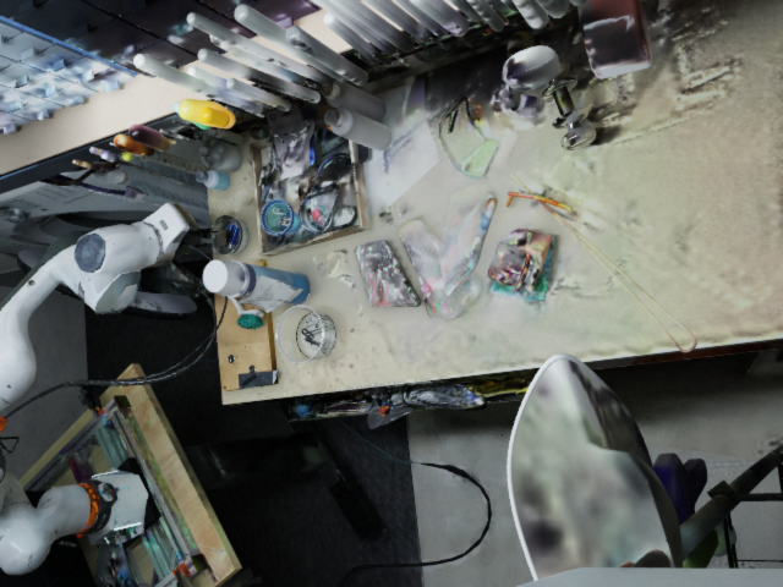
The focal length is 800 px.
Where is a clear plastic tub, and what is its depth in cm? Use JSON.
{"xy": [297, 355], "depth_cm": 161.2}
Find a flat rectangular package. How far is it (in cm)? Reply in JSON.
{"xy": [383, 286], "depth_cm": 153.6}
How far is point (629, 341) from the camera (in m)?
1.314
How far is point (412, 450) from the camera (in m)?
2.524
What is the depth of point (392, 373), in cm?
153.6
